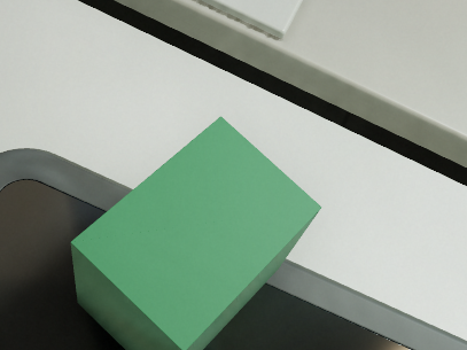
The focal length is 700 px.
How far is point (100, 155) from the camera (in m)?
0.170
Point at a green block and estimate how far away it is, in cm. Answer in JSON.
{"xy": [147, 277], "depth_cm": 11.8}
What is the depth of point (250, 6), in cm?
35.2
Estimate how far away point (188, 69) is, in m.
0.188
